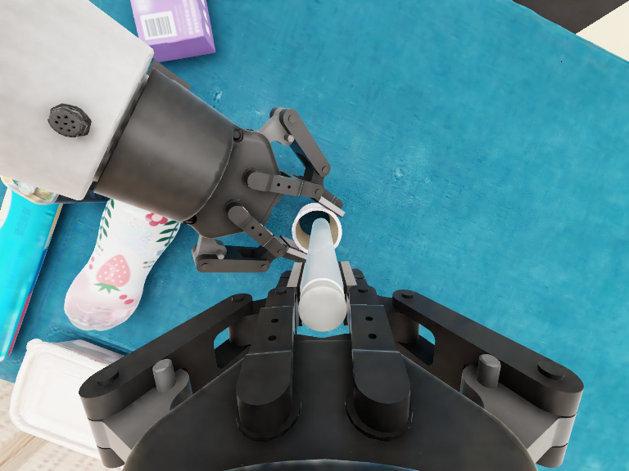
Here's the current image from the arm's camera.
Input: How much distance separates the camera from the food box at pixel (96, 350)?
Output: Roughly 33 centimetres from the viewpoint.
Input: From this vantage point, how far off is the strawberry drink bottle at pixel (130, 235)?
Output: Roughly 25 centimetres from the viewpoint.
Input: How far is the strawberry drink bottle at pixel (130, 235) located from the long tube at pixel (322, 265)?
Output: Straight line: 23 centimetres.
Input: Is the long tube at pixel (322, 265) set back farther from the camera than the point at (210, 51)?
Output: no
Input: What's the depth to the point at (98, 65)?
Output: Looks like 9 centimetres.
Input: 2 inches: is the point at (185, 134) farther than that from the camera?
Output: yes
